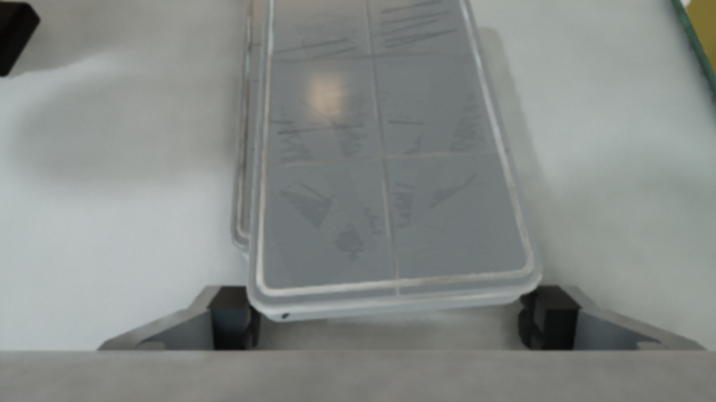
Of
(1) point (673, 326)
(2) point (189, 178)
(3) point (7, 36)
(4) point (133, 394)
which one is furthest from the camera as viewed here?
(3) point (7, 36)

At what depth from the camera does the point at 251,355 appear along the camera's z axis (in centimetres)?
7.7

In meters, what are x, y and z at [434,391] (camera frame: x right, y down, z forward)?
(0.012, 0.029, 0.067)

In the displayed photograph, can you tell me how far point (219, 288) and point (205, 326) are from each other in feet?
0.049

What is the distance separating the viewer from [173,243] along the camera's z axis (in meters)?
0.158

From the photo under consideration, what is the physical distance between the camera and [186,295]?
148 mm

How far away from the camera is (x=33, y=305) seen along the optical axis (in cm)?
14.7

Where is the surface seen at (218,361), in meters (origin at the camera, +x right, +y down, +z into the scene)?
(-0.024, 0.027, 0.075)

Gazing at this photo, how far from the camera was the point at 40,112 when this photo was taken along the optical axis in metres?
0.188

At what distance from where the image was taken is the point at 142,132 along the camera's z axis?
182 millimetres

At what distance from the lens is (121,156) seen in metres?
0.176

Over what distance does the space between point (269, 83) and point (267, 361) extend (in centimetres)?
9.4

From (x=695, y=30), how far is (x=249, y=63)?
0.660 ft

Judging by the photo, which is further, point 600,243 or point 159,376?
point 600,243

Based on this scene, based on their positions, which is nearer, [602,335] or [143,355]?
[143,355]

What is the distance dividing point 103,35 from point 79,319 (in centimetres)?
14.0

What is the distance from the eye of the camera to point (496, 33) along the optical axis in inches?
8.26

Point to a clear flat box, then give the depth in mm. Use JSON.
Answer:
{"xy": [340, 150], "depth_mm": 129}
